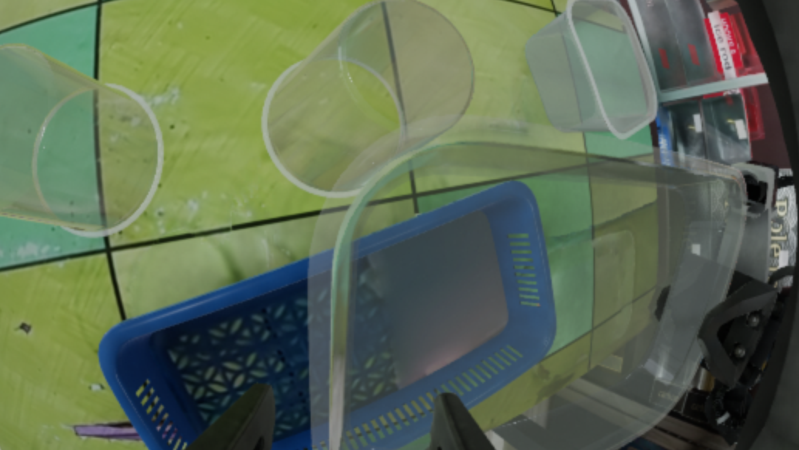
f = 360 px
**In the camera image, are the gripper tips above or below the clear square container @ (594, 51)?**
Below.

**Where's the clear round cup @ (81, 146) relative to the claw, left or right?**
Left.

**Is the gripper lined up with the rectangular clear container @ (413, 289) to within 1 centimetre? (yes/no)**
No.

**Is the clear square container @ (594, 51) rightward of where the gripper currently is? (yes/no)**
Yes.

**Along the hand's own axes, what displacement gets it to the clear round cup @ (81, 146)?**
11.9 cm left, then 6.4 cm up, then 5.2 cm forward.

